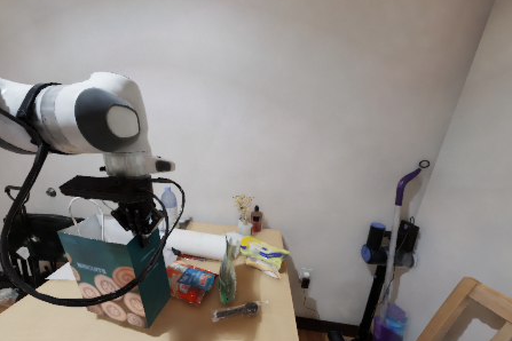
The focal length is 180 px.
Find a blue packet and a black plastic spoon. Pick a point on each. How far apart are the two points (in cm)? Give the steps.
Blue packet: at (206, 282), depth ≈ 65.9 cm
Black plastic spoon: at (218, 312), depth ≈ 56.3 cm
Gap across the image ≈ 7.0 cm
Depth gap = 65.9 − 56.3 = 9.6 cm
Straight-line distance = √(gap across the image² + depth gap²) = √(7.0² + 9.6²) = 11.9 cm
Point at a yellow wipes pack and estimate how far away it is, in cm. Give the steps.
Pixel: (273, 254)
Edges: (240, 243), (282, 260)
Size in the image = √((282 − 240)² + (260 − 243)²) = 45 px
Physical size ≈ 20.5 cm
Depth = focal length × physical size ÷ size in the image = 180 × 20.5 ÷ 45 = 82.0 cm
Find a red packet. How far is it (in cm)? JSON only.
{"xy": [183, 293], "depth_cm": 60.2}
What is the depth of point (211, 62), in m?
0.857
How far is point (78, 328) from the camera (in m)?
0.511
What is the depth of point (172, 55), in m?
0.871
